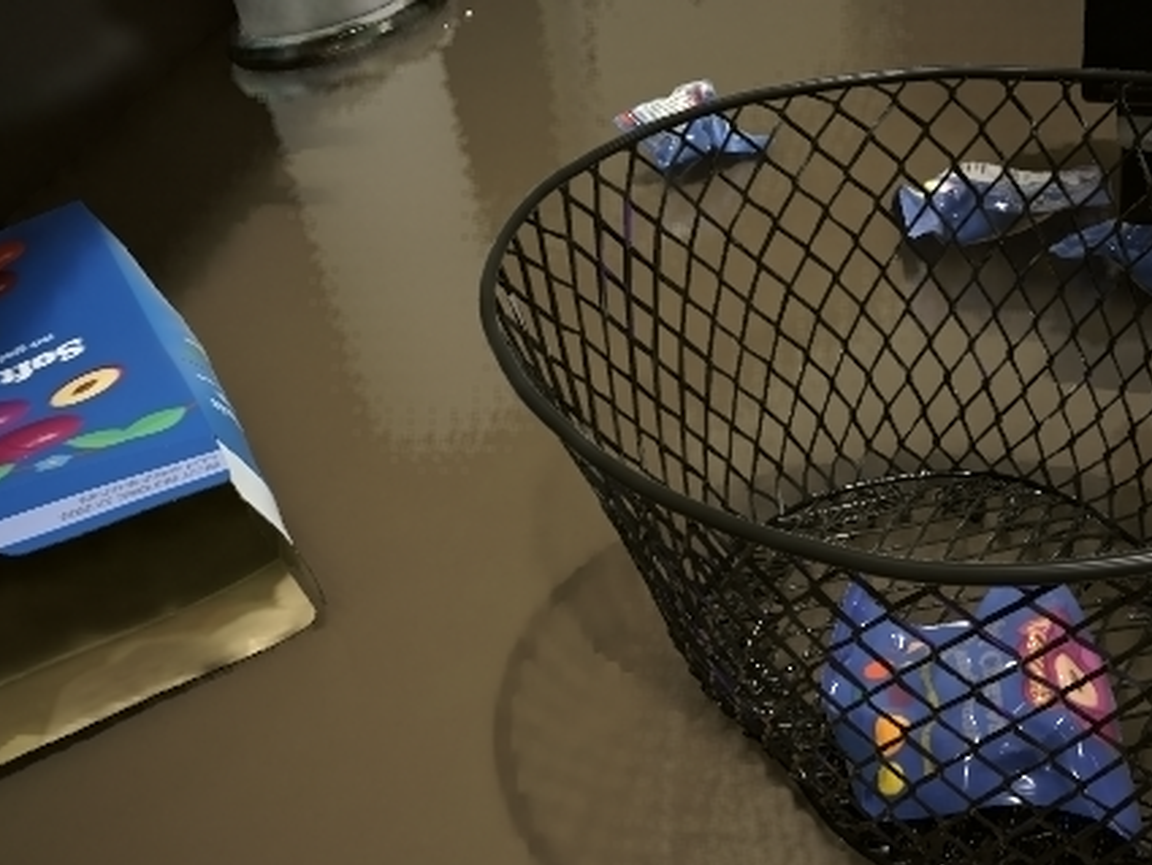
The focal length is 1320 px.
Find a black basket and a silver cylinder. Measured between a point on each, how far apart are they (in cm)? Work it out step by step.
Black basket: at (649, 554), depth ≈ 25.3 cm
Silver cylinder: at (315, 52), depth ≈ 85.4 cm
Offset across the image ≈ 34.1 cm
Depth offset = 85.4 − 25.3 = 60.1 cm
Distance = √(offset across the image² + depth offset²) = √(34.1² + 60.1²) = 69.1 cm
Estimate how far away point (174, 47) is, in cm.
95.5
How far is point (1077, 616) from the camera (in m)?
0.285
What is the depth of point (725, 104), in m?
0.319
